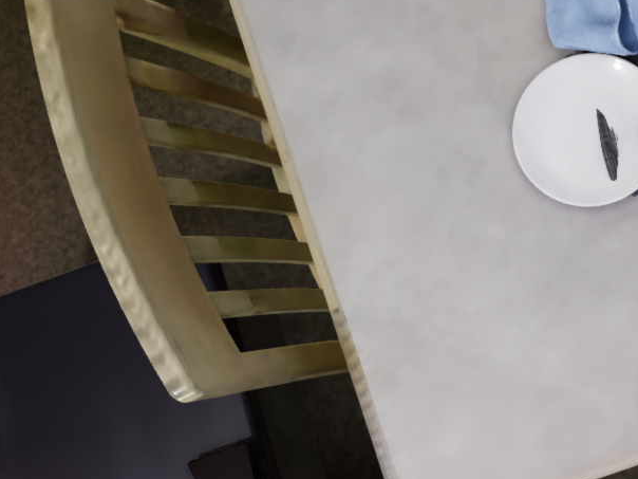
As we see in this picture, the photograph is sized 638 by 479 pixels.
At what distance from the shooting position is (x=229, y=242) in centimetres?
108.6

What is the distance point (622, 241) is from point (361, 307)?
0.247 meters

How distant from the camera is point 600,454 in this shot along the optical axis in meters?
0.921

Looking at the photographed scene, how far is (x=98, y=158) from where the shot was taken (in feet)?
3.149

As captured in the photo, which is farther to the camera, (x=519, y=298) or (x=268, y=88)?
(x=268, y=88)

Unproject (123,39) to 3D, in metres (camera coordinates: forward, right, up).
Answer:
(1.968, -0.341, 0.351)

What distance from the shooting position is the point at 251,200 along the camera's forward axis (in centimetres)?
116.5

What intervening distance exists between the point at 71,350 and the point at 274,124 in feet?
1.712

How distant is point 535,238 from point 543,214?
0.023 metres

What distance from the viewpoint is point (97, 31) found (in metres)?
1.028

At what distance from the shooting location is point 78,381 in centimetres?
141.1

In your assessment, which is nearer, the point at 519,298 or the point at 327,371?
the point at 519,298

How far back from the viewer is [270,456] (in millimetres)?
1348

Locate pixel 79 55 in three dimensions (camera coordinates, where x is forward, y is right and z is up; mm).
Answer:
(992, -209, 162)

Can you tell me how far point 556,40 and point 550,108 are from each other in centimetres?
6.1

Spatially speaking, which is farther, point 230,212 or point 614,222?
point 230,212

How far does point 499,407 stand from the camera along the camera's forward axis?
0.952m
